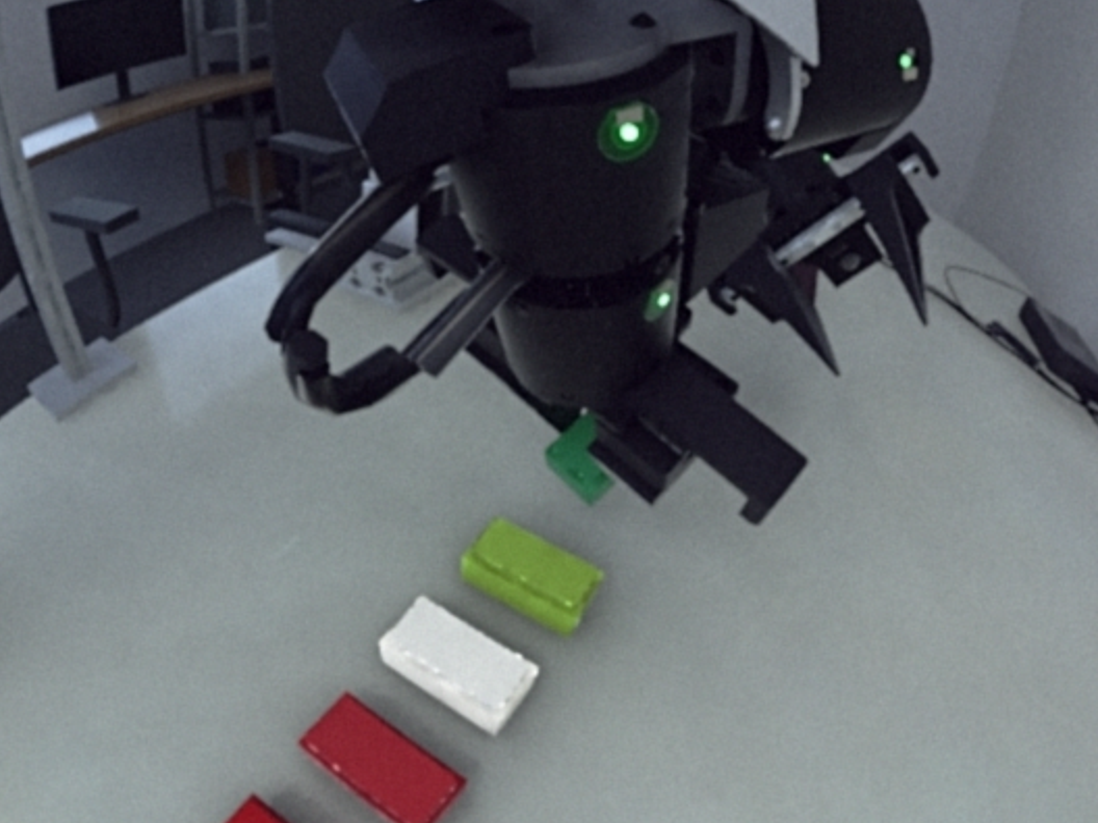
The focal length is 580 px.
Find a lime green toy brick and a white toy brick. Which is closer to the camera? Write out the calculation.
Lime green toy brick: at (518, 578), depth ≈ 27.2 cm
White toy brick: at (429, 651), depth ≈ 24.0 cm
Depths: 24.0 < 27.2
Closer to the camera: white toy brick
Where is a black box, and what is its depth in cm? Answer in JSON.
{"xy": [1053, 343], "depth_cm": 57.3}
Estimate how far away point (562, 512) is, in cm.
33.3
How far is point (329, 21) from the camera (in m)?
1.115
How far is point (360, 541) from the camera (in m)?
0.309
